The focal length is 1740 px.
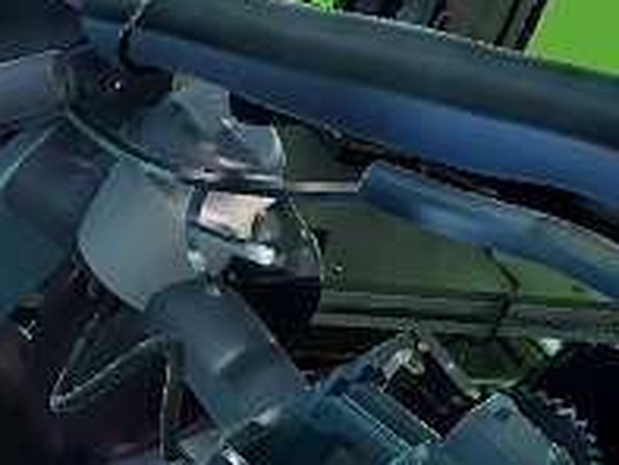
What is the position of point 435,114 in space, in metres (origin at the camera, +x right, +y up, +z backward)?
(0.042, 0.039, -0.575)

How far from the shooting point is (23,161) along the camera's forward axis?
27.91 inches

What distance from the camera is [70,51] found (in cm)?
68.0

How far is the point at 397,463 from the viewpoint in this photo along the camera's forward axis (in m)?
0.572

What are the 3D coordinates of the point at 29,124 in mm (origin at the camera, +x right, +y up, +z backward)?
(-115, 45, -724)

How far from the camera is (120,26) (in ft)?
2.075

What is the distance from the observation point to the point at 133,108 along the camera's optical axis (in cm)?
70.5

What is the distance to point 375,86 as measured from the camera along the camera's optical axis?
0.584 metres

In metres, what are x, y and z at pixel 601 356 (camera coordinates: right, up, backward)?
(0.137, -0.058, -0.812)

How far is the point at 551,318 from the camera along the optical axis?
1386 mm

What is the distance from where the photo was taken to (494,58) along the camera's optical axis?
0.569 meters

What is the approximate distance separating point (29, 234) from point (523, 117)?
25.3 cm

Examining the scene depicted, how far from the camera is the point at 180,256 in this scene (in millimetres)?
673
